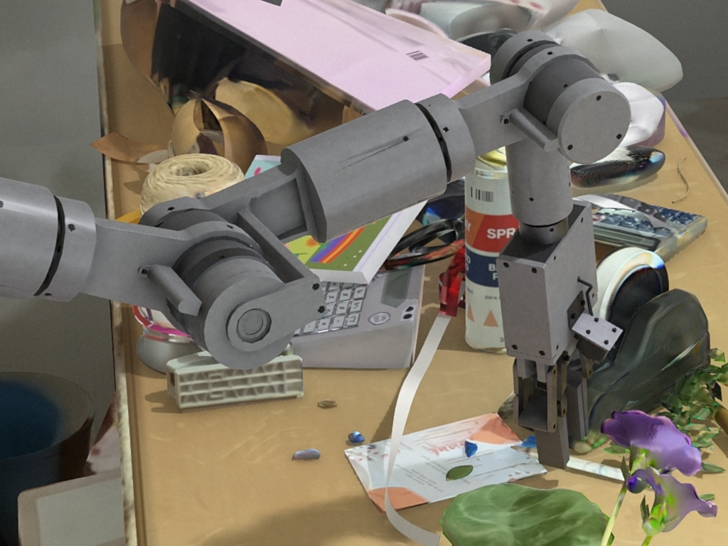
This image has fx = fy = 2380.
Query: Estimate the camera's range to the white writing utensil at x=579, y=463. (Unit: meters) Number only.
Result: 1.94
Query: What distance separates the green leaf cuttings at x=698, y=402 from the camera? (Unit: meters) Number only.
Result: 1.98
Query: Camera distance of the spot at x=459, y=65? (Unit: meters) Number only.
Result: 2.32
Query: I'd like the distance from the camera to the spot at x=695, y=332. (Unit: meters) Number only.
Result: 2.03
